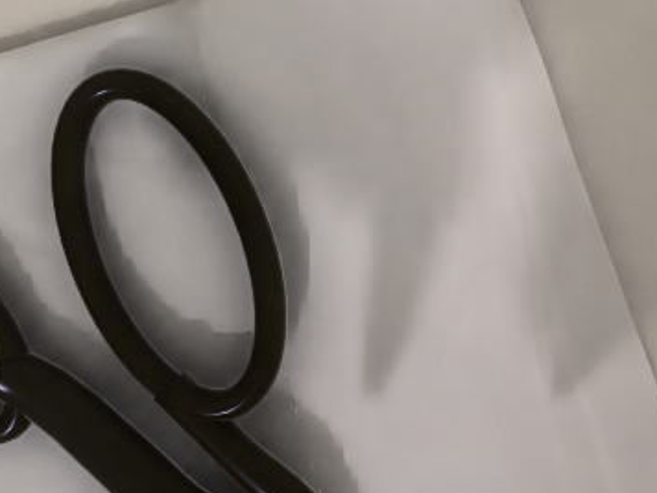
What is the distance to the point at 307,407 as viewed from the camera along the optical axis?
0.724 feet

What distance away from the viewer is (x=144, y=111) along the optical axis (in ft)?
0.699

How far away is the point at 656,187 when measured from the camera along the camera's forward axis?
21.1 cm

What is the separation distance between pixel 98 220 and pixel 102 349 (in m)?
0.032

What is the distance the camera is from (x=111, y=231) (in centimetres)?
21.8

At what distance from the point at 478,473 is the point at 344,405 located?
3.7 cm

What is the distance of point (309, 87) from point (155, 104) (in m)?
0.035

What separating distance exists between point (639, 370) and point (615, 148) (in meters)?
0.054

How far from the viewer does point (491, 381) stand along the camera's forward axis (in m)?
0.215

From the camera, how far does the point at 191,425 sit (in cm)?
20.9

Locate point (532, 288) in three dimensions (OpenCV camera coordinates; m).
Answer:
(0.049, 0.010, 0.212)

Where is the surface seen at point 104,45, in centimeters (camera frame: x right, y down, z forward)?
(-5.2, -4.7, 21.1)

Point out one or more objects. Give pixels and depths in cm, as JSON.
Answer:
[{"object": "black large scissors", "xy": [150, 482], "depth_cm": 21.2}]

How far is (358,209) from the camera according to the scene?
21.2 cm

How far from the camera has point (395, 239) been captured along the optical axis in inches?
8.35
